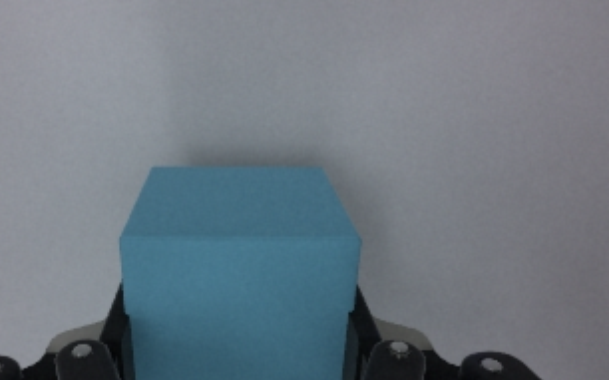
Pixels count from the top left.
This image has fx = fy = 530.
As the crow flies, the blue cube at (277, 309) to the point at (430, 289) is 12.9cm.
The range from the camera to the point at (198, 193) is 15.6cm.
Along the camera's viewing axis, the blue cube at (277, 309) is 13.7cm out.
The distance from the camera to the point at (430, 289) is 24.8cm.
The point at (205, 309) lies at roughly 13.4cm from the camera.
